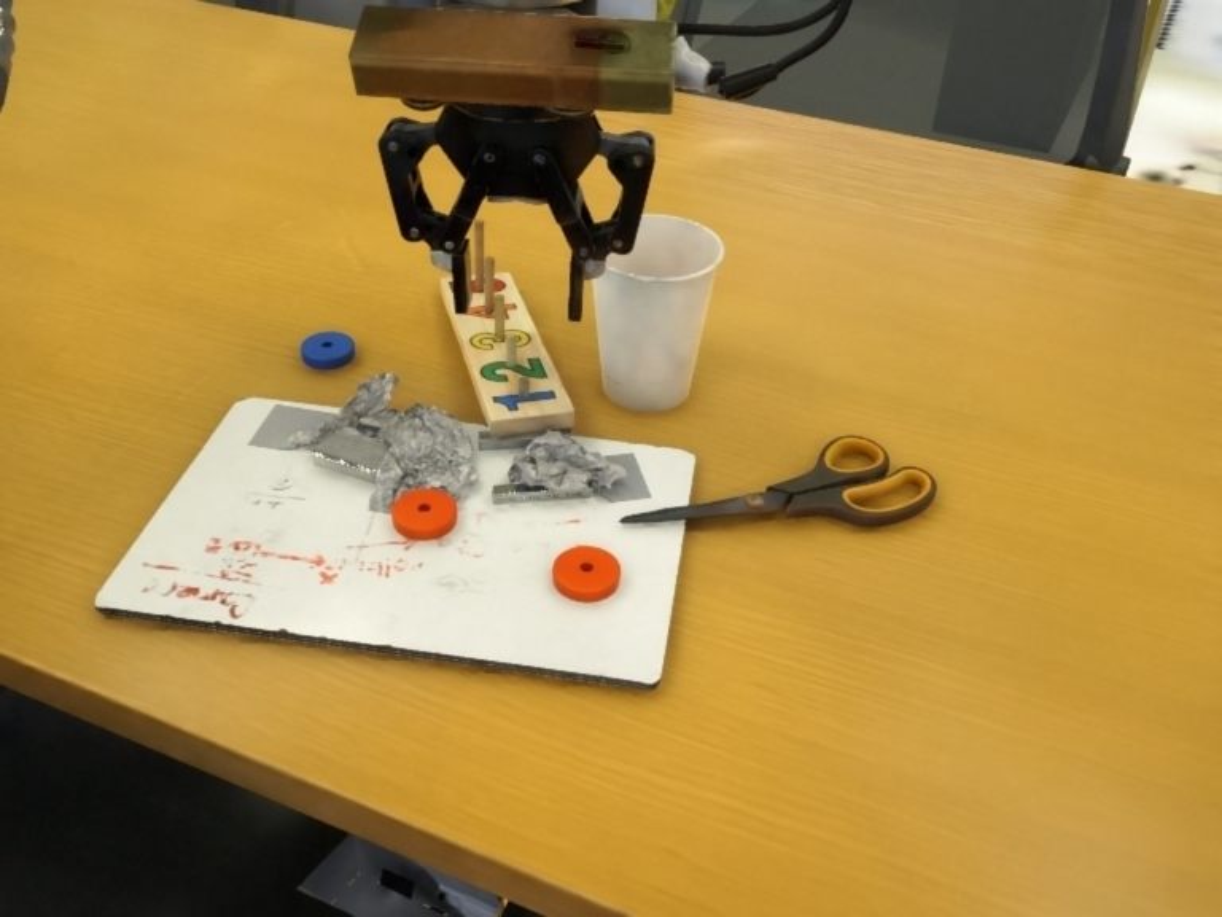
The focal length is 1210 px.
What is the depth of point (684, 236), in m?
0.796
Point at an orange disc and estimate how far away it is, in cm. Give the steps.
Location: (443, 507)
Edges: (391, 515), (457, 515)
Apparent size = 457 − 391 = 66 px
Actual size ≈ 3.7 cm
Distance from the camera = focal length × actual size ÷ apparent size = 1210 × 3.7 ÷ 66 = 67.8 cm
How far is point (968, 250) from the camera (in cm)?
100.9
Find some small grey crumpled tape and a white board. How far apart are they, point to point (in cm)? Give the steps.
Small grey crumpled tape: at (564, 454), depth ≈ 72.9 cm
White board: at (288, 521), depth ≈ 69.0 cm
Gap across the image ≈ 16.1 cm
Depth gap = 72.9 − 69.0 = 3.9 cm
Distance = √(gap across the image² + depth gap²) = √(16.1² + 3.9²) = 16.6 cm
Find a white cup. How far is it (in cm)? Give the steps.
Location: (678, 265)
Edges: (622, 407), (671, 216)
Apparent size = √((671 − 622)² + (407 − 216)²) = 197 px
Actual size ≈ 13.0 cm
Distance from the camera = focal length × actual size ÷ apparent size = 1210 × 13.0 ÷ 197 = 79.8 cm
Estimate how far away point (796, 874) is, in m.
0.527
